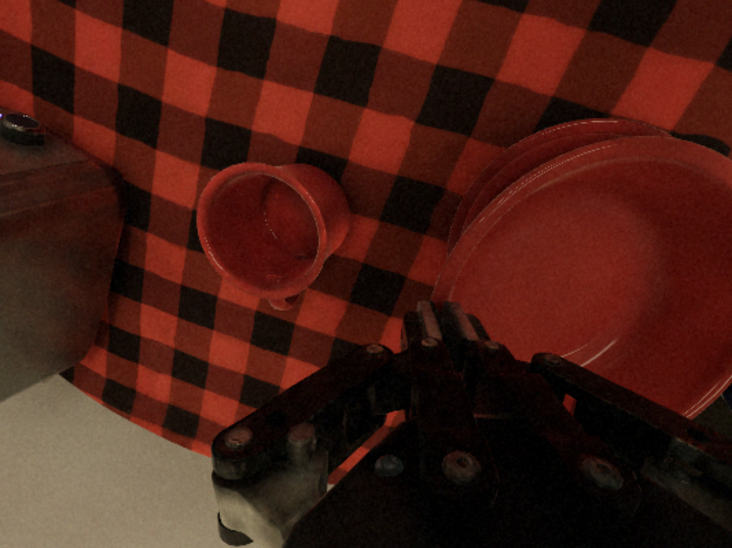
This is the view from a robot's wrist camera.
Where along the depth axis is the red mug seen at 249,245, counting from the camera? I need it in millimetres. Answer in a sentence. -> Measured from the camera, the red mug seen at 249,245 is 313 mm away.
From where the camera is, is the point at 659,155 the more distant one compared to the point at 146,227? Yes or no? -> no
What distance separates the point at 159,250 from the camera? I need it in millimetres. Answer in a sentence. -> The image puts the point at 159,250 at a depth of 382 mm.
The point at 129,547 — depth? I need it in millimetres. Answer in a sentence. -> The estimated depth of the point at 129,547 from the camera is 441 mm.
